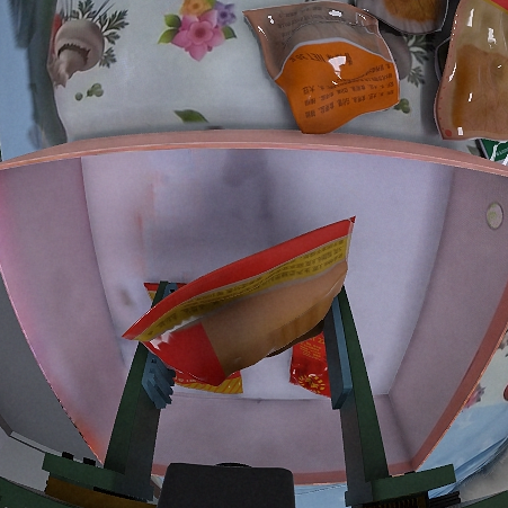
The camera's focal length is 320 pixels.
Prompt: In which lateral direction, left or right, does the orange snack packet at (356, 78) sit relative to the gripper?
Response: Right.

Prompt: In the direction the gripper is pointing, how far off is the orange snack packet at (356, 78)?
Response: Approximately 118 mm.

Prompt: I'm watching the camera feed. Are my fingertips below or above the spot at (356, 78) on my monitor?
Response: Below.

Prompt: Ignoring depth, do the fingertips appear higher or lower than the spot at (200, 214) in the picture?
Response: Lower.

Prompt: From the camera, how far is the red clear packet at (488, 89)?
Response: Approximately 167 mm.

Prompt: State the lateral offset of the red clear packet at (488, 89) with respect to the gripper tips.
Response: Right: 164 mm.

